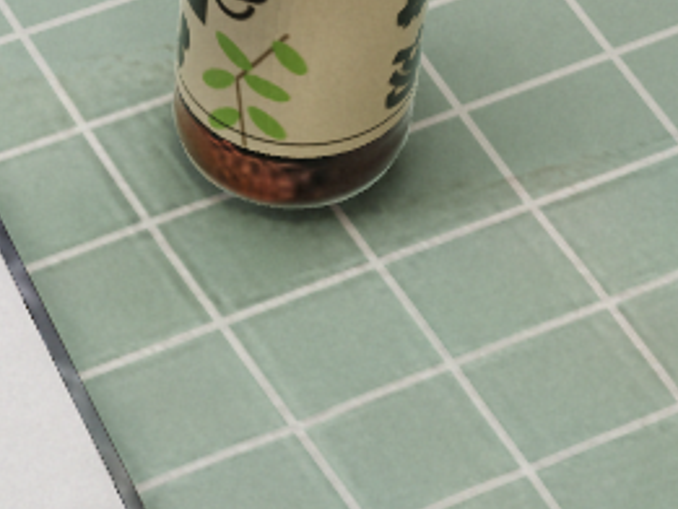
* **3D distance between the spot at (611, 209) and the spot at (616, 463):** 8.5 cm
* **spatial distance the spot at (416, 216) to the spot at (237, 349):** 6.6 cm
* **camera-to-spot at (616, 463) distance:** 97.2 cm
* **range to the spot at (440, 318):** 100.0 cm
